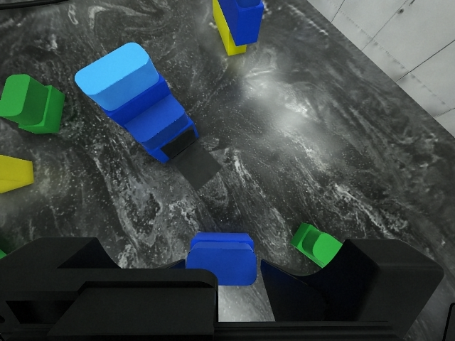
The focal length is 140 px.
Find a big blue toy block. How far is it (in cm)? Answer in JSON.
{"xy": [161, 128], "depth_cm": 14.9}
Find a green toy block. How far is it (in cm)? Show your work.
Position in the image: (15, 102)
Edges: (24, 129), (40, 83)
Apparent span = √((40 - 24)² + (129 - 83)²) = 49 px
Physical span ≈ 6.5 cm
Distance from the camera = focal length · physical span / apparent span = 140 · 6.5 / 49 = 18.6 cm
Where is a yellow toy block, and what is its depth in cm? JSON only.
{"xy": [227, 39], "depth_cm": 22.6}
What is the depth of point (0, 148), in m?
0.20
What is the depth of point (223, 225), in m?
0.18
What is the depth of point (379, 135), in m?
0.22
